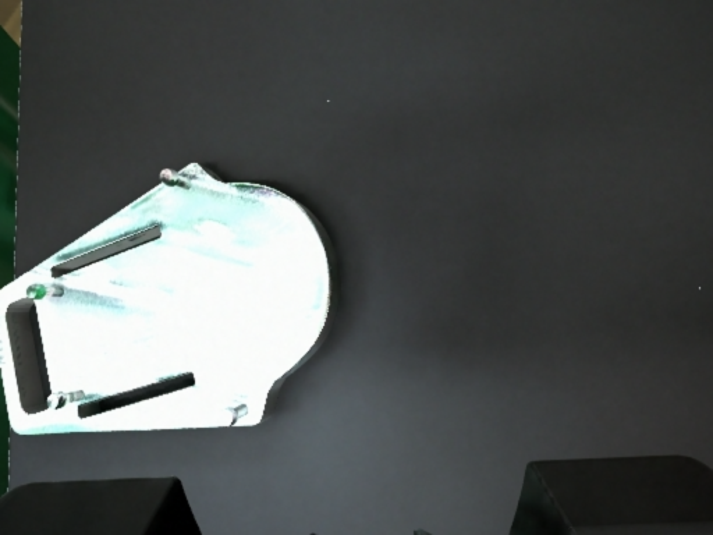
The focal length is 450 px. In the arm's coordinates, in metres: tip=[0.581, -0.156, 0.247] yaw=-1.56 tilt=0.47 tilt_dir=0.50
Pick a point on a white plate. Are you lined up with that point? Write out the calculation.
White plate: pixel (273, 275)
Where the gripper would land: (418, 422)
Offset right in the image ≈ -0.089 m
Offset up in the image ≈ 0.100 m
Image right, in the arm's axes = (cos(yaw), sin(yaw)) = (cos(-1.56), sin(-1.56)) = (0.011, -1.000)
Image up, in the arm's axes = (-sin(yaw), cos(yaw)) = (1.000, 0.011)
Move = offset right × image right + offset up × image up = -0.089 × (0.011, -1.000) + 0.100 × (1.000, 0.011) = (0.099, 0.090) m
Goal = tip + move = (0.581, -0.156) + (0.099, 0.090) = (0.680, -0.066) m
Distance to move = √(0.099² + 0.090²) = 0.134 m
Lined up (within 0.02 m)? 0.134 ≥ 0.02, so no
